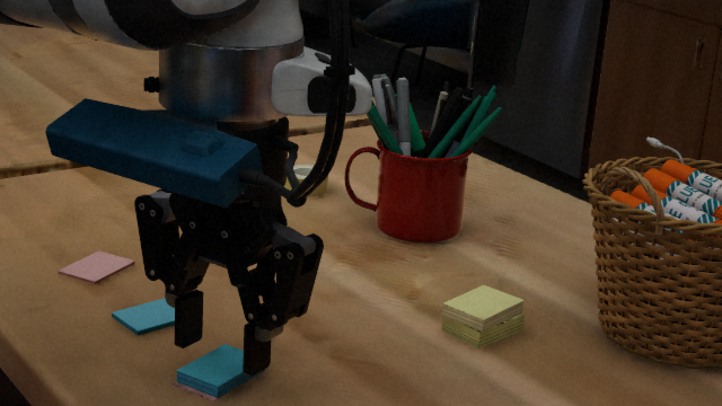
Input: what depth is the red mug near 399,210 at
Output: 1064 millimeters
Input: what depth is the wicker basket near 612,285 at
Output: 879 millimeters
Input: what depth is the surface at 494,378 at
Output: 842 millimeters
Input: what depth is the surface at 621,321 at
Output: 887 millimeters
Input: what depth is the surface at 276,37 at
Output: 710 millimeters
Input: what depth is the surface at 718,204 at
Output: 875 millimeters
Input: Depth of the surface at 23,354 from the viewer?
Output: 845 millimeters
